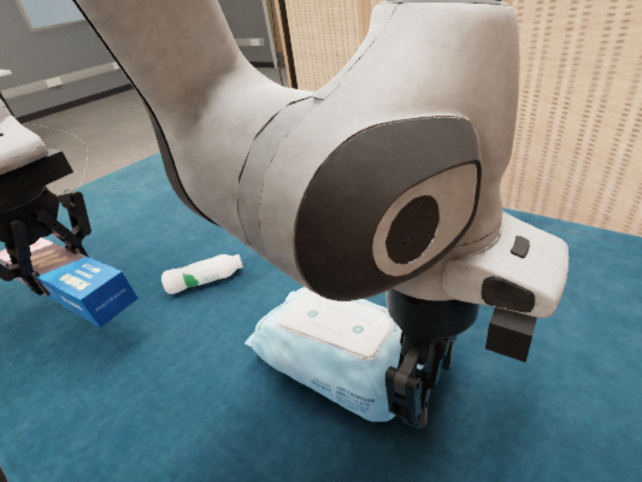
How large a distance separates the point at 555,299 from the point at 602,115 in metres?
0.848

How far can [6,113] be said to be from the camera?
414 mm

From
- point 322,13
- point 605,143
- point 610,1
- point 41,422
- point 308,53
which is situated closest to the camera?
point 41,422

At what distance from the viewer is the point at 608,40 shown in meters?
0.778

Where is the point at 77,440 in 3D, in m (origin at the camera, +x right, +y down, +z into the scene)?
(-0.264, 0.216, 0.431)

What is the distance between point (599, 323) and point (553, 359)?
86 millimetres

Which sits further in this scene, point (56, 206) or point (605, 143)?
point (605, 143)

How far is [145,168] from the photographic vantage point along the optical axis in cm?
107.4

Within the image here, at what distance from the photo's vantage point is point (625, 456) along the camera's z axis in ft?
1.120

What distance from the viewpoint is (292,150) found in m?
0.162

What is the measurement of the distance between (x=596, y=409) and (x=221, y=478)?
370 millimetres

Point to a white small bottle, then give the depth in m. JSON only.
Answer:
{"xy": [186, 274], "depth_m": 0.598}

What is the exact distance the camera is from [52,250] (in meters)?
0.538

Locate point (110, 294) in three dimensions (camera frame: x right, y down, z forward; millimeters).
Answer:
(-248, 63, 469)

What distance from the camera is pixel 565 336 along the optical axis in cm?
45.0

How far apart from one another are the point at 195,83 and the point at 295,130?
0.273 ft

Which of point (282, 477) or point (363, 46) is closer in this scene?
point (363, 46)

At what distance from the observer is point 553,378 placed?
410 mm
